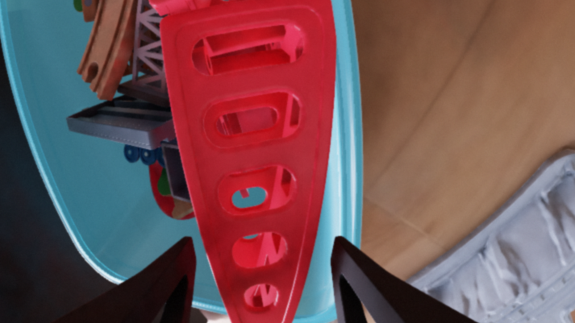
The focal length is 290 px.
Determine if the end effector, advanced 8 cm along its pointing direction, would still be short of the grey moulded slab @ (x=502, y=258).
No.
Could you tell me the side and height adjustment to line the gripper up with the curved wooden track @ (x=105, y=80)? (in centimetres)
10.1 cm left; 5.3 cm up.
Relative to the hand, does the grey moulded slab @ (x=502, y=258) fall on the left or right?
Right.
In tool terms, how much left/right and up/down until the tool tip points at pixel (x=119, y=72)? (in centimetres)
9.4 cm left; 5.6 cm up.
Which gripper-frame move puts the fingers right at pixel (x=447, y=248)? (in centimetres)
19.7 cm right; 11.2 cm down; 10.3 cm forward.
Quick one: depth of the curved wooden track @ (x=105, y=80)? (in centimetres)
16.2 cm.
For the tool to point directly at the grey moulded slab @ (x=502, y=258), does it move up or down in the camera picture?
Down.
